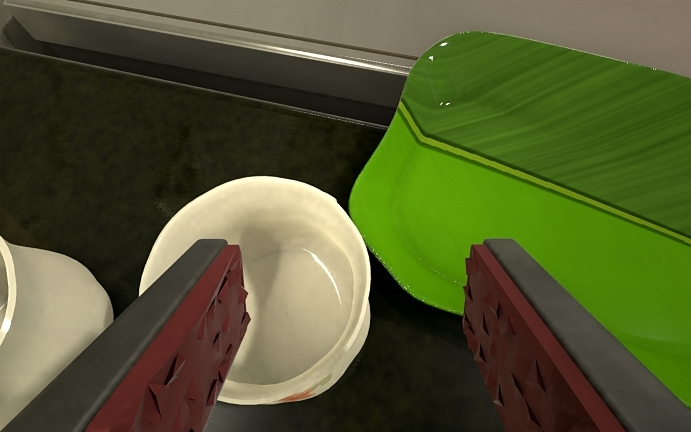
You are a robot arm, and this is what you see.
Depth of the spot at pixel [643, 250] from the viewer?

As far as I can tell, the spot at pixel [643, 250] is 180mm from the camera.

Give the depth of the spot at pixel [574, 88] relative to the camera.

The distance between the lens and the spot at pixel [574, 88] is 200mm.

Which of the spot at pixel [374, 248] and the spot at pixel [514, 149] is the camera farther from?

Of the spot at pixel [374, 248] and the spot at pixel [514, 149], the one with the larger depth is the spot at pixel [514, 149].

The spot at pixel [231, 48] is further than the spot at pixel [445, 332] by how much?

The camera's distance to the spot at pixel [231, 48] is greater than its distance to the spot at pixel [445, 332] by 86mm.

